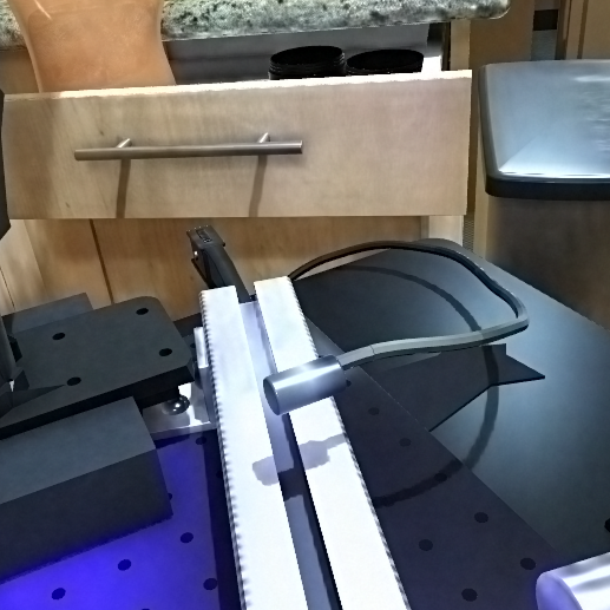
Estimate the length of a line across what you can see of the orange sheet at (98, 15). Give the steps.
Physical size ~ 13.2 cm
Endpoints: (17, 22), (162, 11)
Apparent size = sqrt((162 - 17)**2 + (22 - 11)**2) = 145 px
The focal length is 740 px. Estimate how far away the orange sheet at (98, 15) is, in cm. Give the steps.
Distance = focal length * physical size / apparent size = 740 * 13.2 / 145 = 67.4 cm
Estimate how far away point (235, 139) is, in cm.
63.7
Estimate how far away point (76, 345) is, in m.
0.333
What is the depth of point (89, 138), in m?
0.665
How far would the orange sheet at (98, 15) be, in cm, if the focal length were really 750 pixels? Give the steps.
Distance = focal length * physical size / apparent size = 750 * 13.2 / 145 = 68.3 cm
